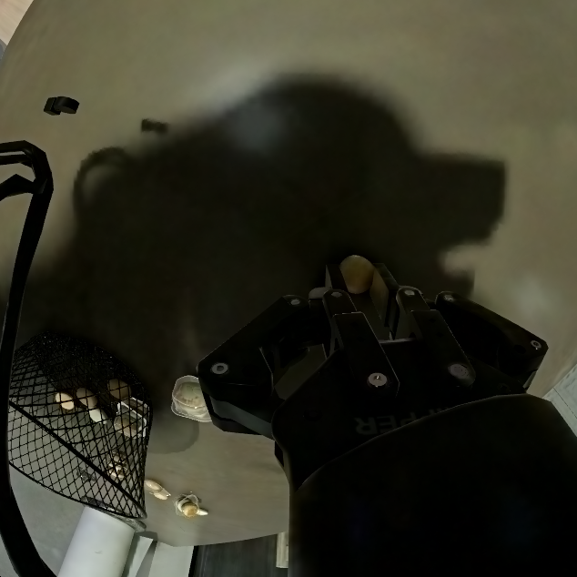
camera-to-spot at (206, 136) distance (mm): 137
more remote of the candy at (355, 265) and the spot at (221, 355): candy at (355, 265)
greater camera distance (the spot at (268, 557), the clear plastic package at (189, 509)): spot at (268, 557)
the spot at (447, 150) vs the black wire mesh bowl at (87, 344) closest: spot at (447, 150)
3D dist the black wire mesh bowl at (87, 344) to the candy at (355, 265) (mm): 219
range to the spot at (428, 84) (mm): 118
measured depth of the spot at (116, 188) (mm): 149
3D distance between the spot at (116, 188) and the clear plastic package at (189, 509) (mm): 409
